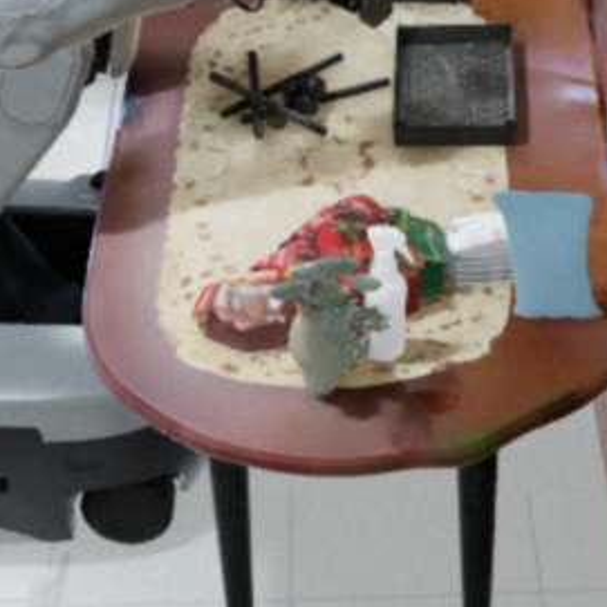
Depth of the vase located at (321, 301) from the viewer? 2.47 m.
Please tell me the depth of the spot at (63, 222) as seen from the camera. 3.46 m.
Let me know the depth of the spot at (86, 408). 3.13 m.
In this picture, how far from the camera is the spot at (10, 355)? 3.17 m.
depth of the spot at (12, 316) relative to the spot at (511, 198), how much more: 0.75 m.
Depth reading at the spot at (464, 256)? 2.67 m.
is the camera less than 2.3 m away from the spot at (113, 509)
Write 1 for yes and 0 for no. 0
